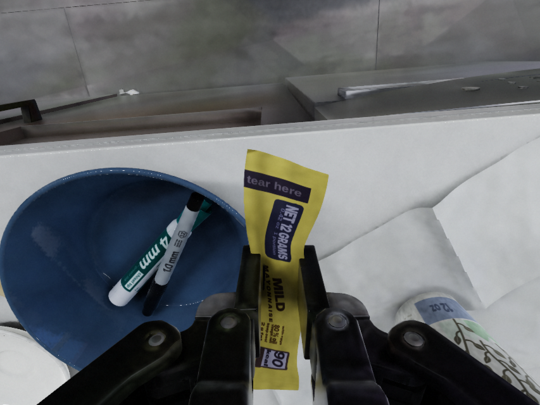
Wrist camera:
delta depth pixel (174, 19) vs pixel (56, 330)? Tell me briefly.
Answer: Along the depth axis, pixel (174, 19) lies beyond pixel (56, 330) by 71.0cm.
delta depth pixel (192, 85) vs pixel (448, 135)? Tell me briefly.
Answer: Along the depth axis, pixel (192, 85) lies beyond pixel (448, 135) by 78.2cm.
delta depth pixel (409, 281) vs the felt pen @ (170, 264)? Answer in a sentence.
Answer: Along the depth axis, pixel (409, 281) lies beyond the felt pen @ (170, 264) by 5.0cm.
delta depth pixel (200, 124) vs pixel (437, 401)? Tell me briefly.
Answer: Along the depth axis, pixel (200, 124) lies beyond pixel (437, 401) by 38.3cm.
